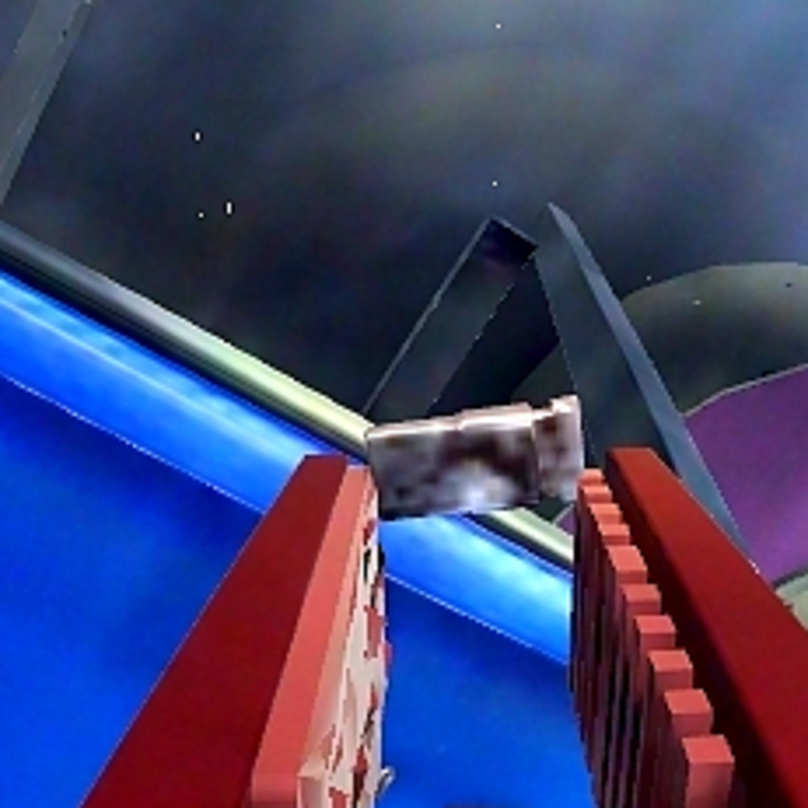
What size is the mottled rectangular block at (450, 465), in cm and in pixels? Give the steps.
Real size ≈ 1.7 cm
Endpoints: (371, 476), (583, 448)
Size in pixels = √((583 − 371)² + (476 − 448)²) = 214 px
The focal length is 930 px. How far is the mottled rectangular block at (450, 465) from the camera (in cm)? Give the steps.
Depth = focal length × real size / size in pixels = 930 × 1.7 / 214 = 7.4 cm
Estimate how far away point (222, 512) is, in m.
0.149
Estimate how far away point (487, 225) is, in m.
0.696
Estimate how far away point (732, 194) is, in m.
0.805
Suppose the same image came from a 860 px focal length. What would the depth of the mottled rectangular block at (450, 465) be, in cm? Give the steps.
Depth = focal length × real size / size in pixels = 860 × 1.7 / 214 = 6.8 cm
